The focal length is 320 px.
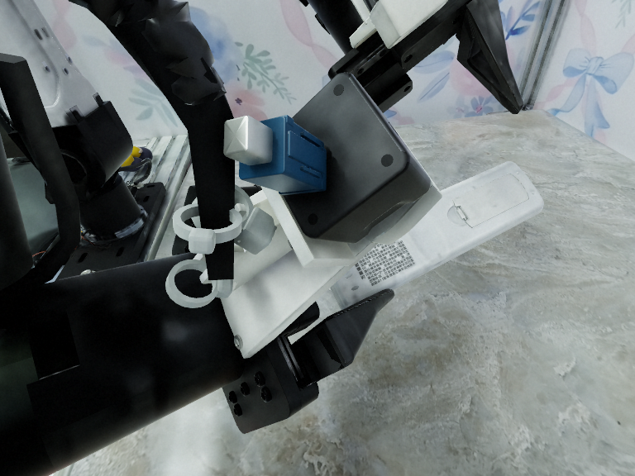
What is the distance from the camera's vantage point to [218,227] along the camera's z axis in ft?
0.246

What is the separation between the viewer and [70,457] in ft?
0.326

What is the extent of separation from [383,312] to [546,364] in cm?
14.2

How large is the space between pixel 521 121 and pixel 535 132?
2.18 inches

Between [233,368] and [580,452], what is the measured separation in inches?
9.67

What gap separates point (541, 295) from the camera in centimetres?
29.4

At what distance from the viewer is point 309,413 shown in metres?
0.244

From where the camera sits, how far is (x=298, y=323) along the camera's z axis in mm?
127

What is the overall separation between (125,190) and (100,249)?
0.075 meters

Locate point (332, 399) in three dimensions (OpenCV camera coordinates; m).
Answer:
(0.014, 0.128, 0.249)

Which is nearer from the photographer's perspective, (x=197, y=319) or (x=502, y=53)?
(x=197, y=319)

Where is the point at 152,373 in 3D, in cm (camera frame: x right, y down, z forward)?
(-5.1, 4.3, 10.5)

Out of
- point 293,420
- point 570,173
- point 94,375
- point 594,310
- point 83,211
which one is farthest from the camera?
point 570,173

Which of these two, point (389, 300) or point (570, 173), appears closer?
point (389, 300)

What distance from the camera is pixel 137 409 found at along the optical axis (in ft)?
0.345

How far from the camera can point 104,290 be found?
0.109 meters

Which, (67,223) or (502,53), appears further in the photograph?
(502,53)

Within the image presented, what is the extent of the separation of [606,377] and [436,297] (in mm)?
145

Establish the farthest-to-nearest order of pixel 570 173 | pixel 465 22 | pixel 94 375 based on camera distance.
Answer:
pixel 570 173 → pixel 465 22 → pixel 94 375

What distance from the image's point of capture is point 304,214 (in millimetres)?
77

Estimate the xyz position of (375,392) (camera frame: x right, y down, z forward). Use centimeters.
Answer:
(4.8, 12.3, 24.9)

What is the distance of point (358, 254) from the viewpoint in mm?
96

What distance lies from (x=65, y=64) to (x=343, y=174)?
1.204 ft
